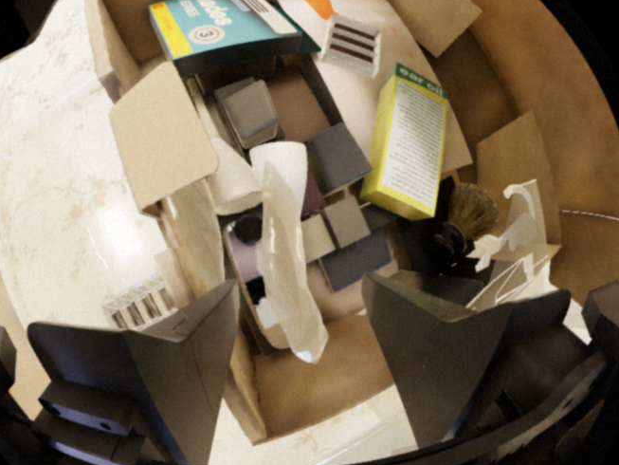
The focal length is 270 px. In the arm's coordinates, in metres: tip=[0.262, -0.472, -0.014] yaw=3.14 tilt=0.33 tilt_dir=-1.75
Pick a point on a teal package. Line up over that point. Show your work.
Teal package: pixel (257, 29)
Spot straight below the gripper: (295, 281)
Gap right in the image ≈ -0.013 m
Gap up in the image ≈ 0.150 m
Image right, in the arm's axes = (cos(yaw), sin(yaw)) = (cos(3.14), sin(3.14)) = (-1.000, 0.002)
Image up, in the arm's axes = (-sin(yaw), cos(yaw)) = (-0.002, -1.000)
Move = gap right × image right + gap up × image up = -0.013 × (-1.000, 0.002) + 0.150 × (-0.002, -1.000) = (0.013, -0.150) m
New position = tip + move = (0.262, -0.472) + (0.013, -0.150) = (0.275, -0.622) m
Distance to move = √(0.013² + (-0.150)²) = 0.151 m
Lined up already (within 0.02 m)? 0.151 ≥ 0.02, so no
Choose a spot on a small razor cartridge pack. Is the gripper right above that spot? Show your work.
Small razor cartridge pack: pixel (353, 51)
Spot straight below the gripper: (295, 281)
Gap right in the image ≈ 0.057 m
Gap up in the image ≈ 0.159 m
Image right, in the arm's axes = (cos(yaw), sin(yaw)) = (cos(3.14), sin(3.14)) = (-1.000, 0.002)
Image up, in the arm's axes = (-sin(yaw), cos(yaw)) = (-0.002, -1.000)
Move = gap right × image right + gap up × image up = 0.057 × (-1.000, 0.002) + 0.159 × (-0.002, -1.000) = (-0.057, -0.159) m
New position = tip + move = (0.262, -0.472) + (-0.057, -0.159) = (0.205, -0.631) m
Distance to move = √((-0.057)² + (-0.159)²) = 0.169 m
Lined up (within 0.02 m)? 0.169 ≥ 0.02, so no
